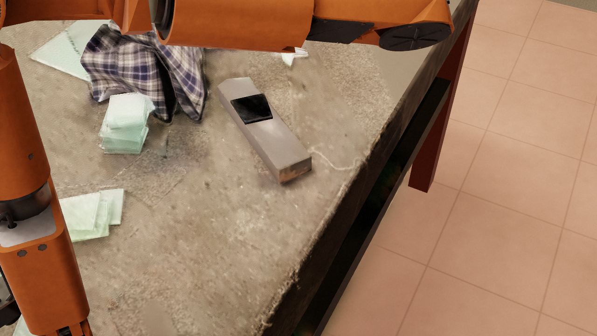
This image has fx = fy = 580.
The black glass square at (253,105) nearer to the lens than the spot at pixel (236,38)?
No.
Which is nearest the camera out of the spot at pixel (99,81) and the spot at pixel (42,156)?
spot at pixel (42,156)
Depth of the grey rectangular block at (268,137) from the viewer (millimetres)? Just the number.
750
